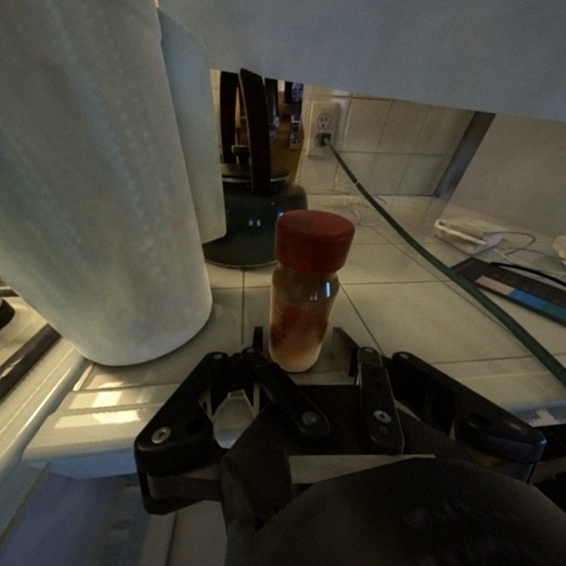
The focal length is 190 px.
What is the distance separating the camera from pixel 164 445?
0.056 metres

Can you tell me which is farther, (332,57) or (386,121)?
(386,121)

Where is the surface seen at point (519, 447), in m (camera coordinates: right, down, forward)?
(0.080, 0.056, 0.068)

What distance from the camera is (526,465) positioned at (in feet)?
0.225

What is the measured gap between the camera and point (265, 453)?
0.058 meters

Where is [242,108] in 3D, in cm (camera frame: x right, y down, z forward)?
(-5.9, -24.5, 28.4)

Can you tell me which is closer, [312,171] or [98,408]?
[98,408]

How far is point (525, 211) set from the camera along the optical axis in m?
0.487

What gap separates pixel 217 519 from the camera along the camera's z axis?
0.655 feet

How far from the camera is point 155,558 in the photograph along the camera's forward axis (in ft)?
0.509

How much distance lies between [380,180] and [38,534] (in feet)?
2.813

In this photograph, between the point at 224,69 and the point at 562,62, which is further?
the point at 562,62

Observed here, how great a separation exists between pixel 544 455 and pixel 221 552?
40.2 cm

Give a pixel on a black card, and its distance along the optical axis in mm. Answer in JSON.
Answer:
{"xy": [478, 274], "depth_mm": 293}

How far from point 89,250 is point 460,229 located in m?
0.488

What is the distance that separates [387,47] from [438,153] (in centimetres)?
56.8

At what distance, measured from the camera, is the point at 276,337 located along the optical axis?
0.135 metres

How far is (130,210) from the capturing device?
0.095 m
